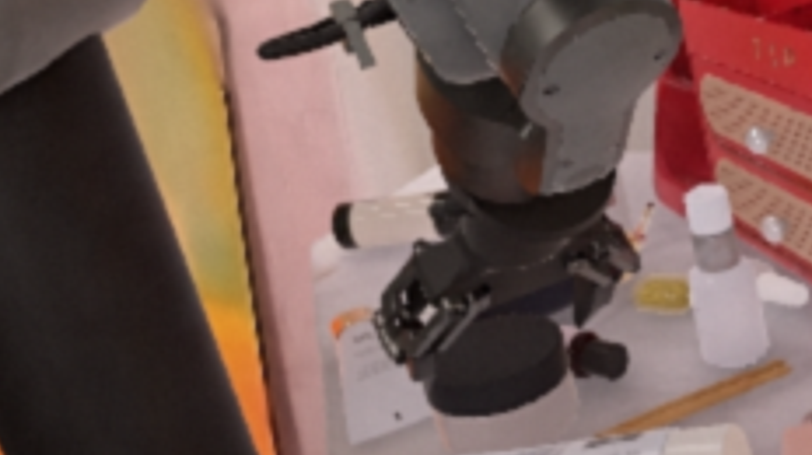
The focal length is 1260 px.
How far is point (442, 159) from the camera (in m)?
0.498
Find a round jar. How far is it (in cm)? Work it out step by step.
Pixel: (547, 421)
Edge pixels: (441, 438), (576, 403)
Size in the image = sqrt((576 - 441)^2 + (438 - 403)^2) = 139 px
Physical size: about 7.8 cm
Distance from the camera = focal length * physical size / size in the image = 1260 * 7.8 / 139 = 70.7 cm
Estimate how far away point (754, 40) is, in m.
0.703
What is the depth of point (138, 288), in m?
0.658
